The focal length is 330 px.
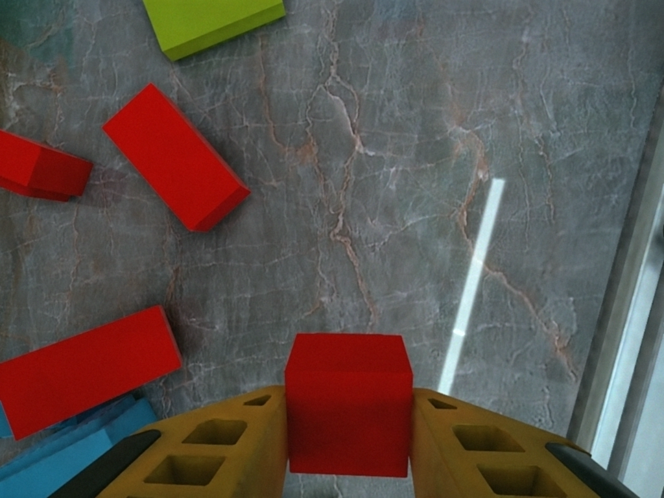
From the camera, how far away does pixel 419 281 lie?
173 millimetres

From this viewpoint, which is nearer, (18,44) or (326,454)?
(326,454)

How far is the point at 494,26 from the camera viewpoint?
0.170m

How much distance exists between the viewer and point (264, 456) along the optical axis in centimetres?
6.5

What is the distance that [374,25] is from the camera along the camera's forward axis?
173 mm

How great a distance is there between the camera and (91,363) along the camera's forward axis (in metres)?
0.145

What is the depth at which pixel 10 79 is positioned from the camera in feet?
0.590

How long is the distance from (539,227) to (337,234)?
0.343 ft

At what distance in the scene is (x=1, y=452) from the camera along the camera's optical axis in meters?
0.182

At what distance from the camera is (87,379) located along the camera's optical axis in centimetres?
14.3

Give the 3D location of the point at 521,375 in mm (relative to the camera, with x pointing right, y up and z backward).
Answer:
(98, -66, -172)

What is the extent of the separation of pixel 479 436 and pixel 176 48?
0.653 feet

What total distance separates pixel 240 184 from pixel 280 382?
0.105 metres

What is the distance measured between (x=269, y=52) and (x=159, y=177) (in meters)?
0.087

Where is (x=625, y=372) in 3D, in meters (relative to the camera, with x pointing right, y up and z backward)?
(0.152, -0.064, -0.171)

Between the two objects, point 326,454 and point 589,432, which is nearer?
point 326,454

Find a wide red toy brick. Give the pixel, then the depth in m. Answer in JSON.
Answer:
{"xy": [155, 146], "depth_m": 0.153}

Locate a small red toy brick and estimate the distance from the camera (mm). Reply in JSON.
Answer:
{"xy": [346, 434], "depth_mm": 85}
